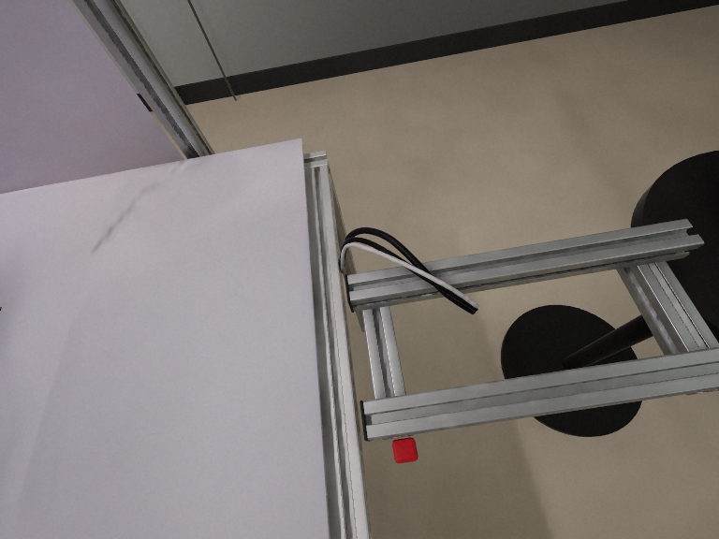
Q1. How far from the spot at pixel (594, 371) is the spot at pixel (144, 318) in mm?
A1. 442

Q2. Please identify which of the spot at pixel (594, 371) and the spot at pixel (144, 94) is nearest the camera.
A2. spot at pixel (594, 371)

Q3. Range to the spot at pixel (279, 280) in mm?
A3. 381

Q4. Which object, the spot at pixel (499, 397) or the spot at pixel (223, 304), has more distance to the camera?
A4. spot at pixel (223, 304)

